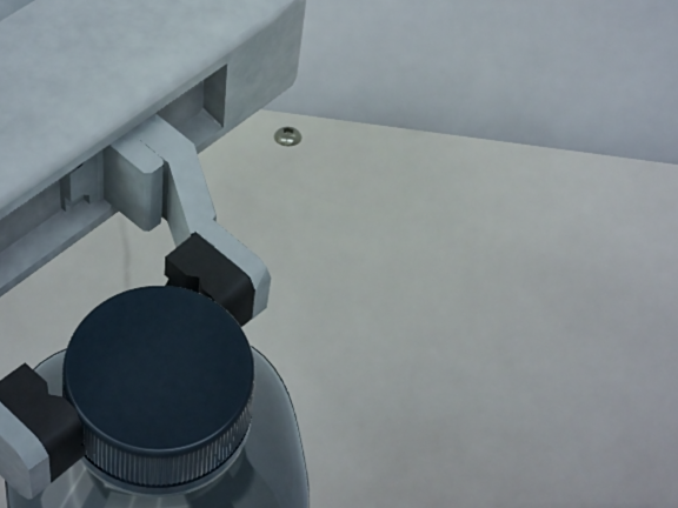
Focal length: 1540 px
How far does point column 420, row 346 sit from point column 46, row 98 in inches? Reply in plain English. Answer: Around 12.7 inches, point to point.
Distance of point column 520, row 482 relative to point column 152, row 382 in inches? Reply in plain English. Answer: That's roughly 11.9 inches.
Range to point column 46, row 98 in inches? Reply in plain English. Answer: About 13.0 inches from the camera.
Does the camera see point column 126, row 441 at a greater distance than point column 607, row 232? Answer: no
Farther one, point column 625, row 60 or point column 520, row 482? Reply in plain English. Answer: Point column 625, row 60 sits farther back.
